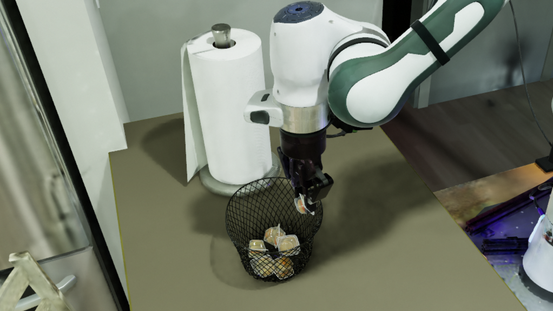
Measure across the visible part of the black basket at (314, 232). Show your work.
True size ≈ 17.0 cm
Opposite edges: (225, 214), (313, 241)
Size in pixels = sqrt((313 - 225)^2 + (241 - 214)^2) = 92 px
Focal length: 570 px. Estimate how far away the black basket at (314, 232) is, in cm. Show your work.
Depth = focal length * true size / size in pixels = 570 * 17.0 / 92 = 105.3 cm
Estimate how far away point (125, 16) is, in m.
1.874
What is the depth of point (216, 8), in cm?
197.0
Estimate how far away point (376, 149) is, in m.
1.345
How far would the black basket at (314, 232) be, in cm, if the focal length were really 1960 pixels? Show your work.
Depth = focal length * true size / size in pixels = 1960 * 17.0 / 92 = 362.2 cm
